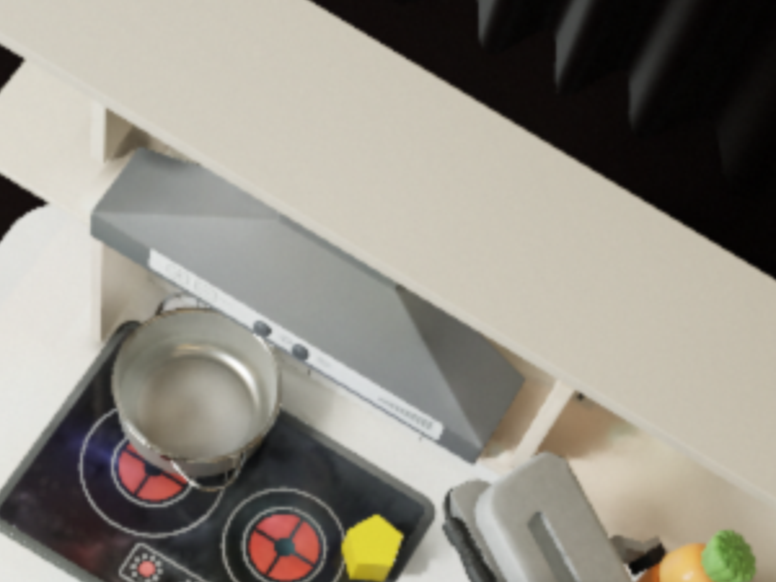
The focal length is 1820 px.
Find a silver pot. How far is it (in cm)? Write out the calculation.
Pixel: (169, 409)
Edges: (120, 349), (263, 435)
Span in pixels = sqrt((263 - 120)^2 + (435 - 349)^2) = 167 px
True span ≈ 12.0 cm
Depth = focal length * true span / span in pixels = 1820 * 12.0 / 167 = 130.8 cm
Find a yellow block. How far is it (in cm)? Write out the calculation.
Pixel: (376, 557)
Edges: (359, 579), (380, 517)
Span in pixels = sqrt((380 - 359)^2 + (579 - 517)^2) = 65 px
True span ≈ 4.8 cm
Depth = focal length * true span / span in pixels = 1820 * 4.8 / 65 = 134.4 cm
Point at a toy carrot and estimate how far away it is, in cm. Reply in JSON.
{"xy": [694, 578], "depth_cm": 99.9}
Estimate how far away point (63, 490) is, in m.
1.316
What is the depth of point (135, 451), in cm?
133.5
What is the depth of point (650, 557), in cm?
102.0
